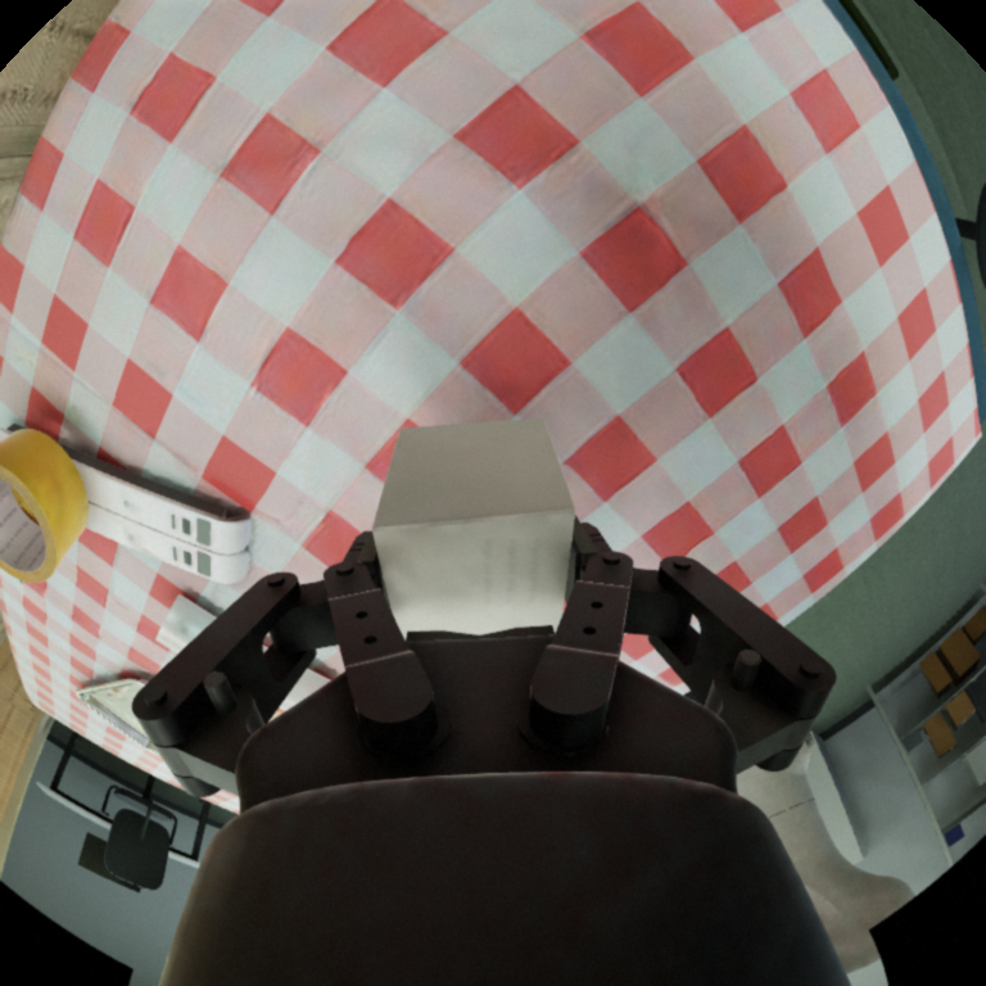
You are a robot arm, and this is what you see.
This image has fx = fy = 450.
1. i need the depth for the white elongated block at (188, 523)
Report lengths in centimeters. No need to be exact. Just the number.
24
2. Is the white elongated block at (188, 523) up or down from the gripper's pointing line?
down
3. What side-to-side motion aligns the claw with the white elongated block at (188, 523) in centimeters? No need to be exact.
left 18
